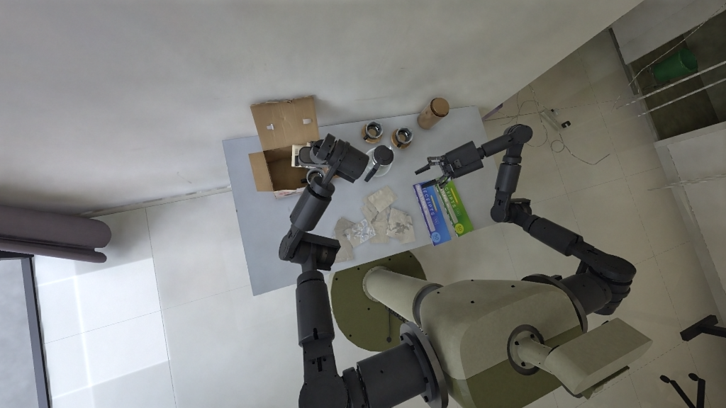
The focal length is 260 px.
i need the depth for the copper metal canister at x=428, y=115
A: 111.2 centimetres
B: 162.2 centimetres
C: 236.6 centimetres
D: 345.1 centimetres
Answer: A
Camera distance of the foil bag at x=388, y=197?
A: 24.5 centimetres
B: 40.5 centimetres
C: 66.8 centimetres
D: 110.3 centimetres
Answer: D
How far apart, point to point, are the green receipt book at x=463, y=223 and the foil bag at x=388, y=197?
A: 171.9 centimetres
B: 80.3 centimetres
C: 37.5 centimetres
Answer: C
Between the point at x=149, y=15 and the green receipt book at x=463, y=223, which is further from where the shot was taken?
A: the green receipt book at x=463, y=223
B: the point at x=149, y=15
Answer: A
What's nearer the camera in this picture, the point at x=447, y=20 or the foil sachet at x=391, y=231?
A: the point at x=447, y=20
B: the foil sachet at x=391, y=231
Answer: A
